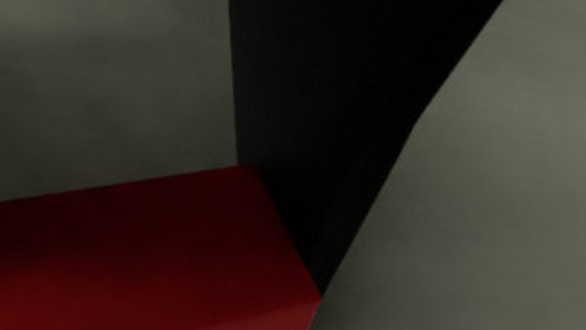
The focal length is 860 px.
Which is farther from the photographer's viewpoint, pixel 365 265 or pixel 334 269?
pixel 365 265

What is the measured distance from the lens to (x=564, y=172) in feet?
0.634

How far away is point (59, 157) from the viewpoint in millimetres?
164

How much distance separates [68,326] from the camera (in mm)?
99

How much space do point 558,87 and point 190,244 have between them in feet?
0.446

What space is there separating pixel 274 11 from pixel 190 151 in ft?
0.201

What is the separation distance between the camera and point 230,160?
173mm

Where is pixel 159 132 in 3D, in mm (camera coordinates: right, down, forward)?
(-27, -7, 174)

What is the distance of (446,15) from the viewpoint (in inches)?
3.58

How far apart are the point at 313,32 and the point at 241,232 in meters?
0.028

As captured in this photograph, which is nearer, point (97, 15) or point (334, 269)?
point (334, 269)

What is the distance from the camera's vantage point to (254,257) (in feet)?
0.369

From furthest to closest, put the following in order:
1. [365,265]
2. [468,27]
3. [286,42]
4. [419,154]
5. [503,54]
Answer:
[503,54] > [419,154] > [365,265] > [286,42] > [468,27]

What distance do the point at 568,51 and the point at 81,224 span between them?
162 mm

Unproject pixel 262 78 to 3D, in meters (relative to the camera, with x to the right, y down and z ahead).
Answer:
(-0.004, -0.012, 0.122)

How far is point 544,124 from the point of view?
205 mm

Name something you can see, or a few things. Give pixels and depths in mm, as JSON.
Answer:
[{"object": "red rectangular block", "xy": [213, 256], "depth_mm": 111}]

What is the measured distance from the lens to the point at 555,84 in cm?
21.8
